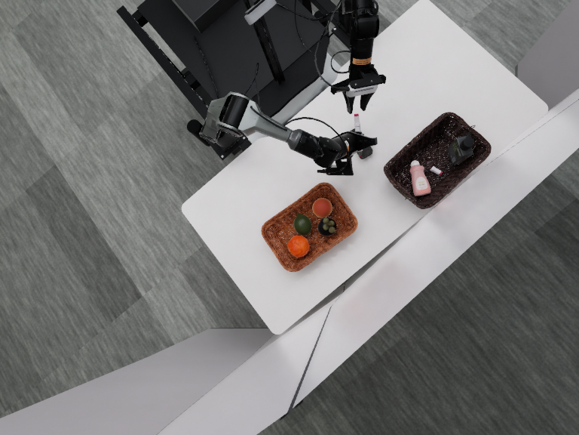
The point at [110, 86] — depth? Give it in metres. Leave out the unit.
2.35
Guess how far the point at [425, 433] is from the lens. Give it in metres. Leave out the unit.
1.77
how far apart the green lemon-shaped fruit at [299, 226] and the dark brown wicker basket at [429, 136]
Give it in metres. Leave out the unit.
0.53
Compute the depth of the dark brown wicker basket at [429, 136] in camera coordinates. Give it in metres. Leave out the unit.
1.17
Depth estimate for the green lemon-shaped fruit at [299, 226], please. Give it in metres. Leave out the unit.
1.17
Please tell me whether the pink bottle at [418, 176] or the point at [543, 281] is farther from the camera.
point at [543, 281]
